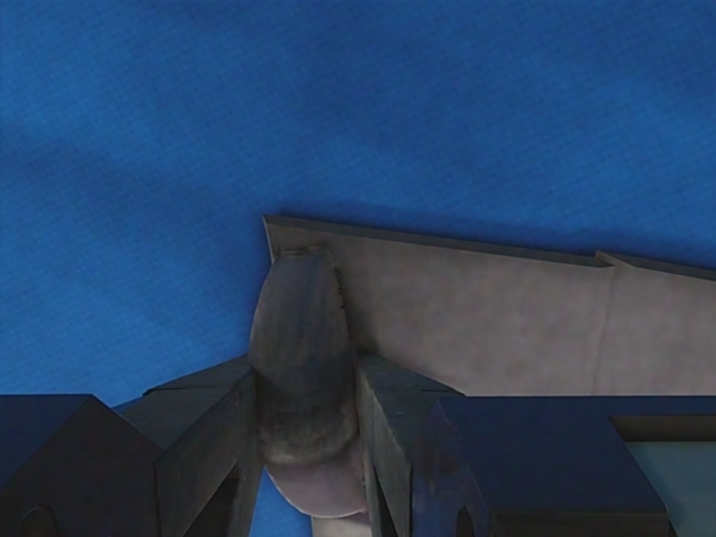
Prompt: Estimate the true distance between the spot at (x=409, y=183) and the spot at (x=572, y=302).
Response: The direct distance between the spot at (x=409, y=183) and the spot at (x=572, y=302) works out to 3.2 cm.

Prompt: How far back from the lens is the spot at (x=62, y=314)?
Response: The camera sees the spot at (x=62, y=314) at a depth of 15.7 cm.

Prompt: How far does the camera sit from the spot at (x=572, y=302)?
Response: Seen from the camera, the spot at (x=572, y=302) lies at a depth of 13.5 cm.

Prompt: Give me the range from the camera to the spot at (x=69, y=63).
Response: Looking through the camera, the spot at (x=69, y=63) is about 14.7 cm away.

Prompt: Depth of the spot at (x=220, y=312) from the viewer?
Response: The depth of the spot at (x=220, y=312) is 15.1 cm.

Prompt: From where this photo was taken, how far away is the spot at (x=639, y=318)?
Response: The distance from the camera to the spot at (x=639, y=318) is 13.3 cm.

Prompt: depth from camera for the spot at (x=517, y=92)
Response: Measured from the camera, the spot at (x=517, y=92) is 13.5 cm away.

